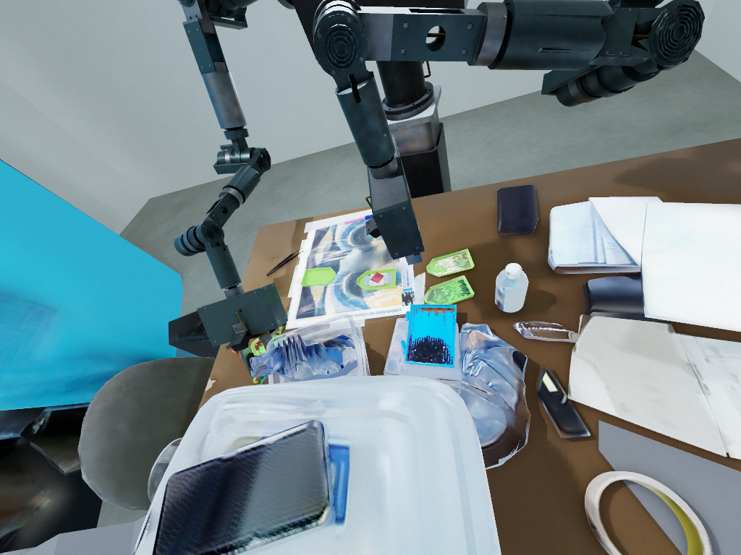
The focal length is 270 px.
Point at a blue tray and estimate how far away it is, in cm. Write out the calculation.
Location: (425, 329)
Endpoints: (427, 365), (429, 304)
Span in pixels = sqrt((429 - 427)^2 + (365 - 304)^2) = 61 px
True span ≈ 11.2 cm
Distance = focal length * true span / span in pixels = 270 * 11.2 / 61 = 49.6 cm
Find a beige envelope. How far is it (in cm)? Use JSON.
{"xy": [644, 393], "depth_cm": 34.7}
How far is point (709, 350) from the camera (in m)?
0.34
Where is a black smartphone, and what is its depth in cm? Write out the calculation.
Location: (212, 508)
Endpoints: (157, 528), (327, 469)
Span in pixels = sqrt((327 - 157)^2 + (528 - 469)^2) = 180 px
True span ≈ 18.2 cm
Distance = focal length * true span / span in pixels = 270 * 18.2 / 180 = 27.3 cm
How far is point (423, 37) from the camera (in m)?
0.25
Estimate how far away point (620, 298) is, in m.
0.41
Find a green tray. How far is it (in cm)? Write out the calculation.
Location: (443, 295)
Endpoints: (424, 300), (469, 285)
Span in pixels = sqrt((469 - 424)^2 + (300 - 285)^2) = 47 px
True span ≈ 9.0 cm
Distance = focal length * true span / span in pixels = 270 * 9.0 / 47 = 51.7 cm
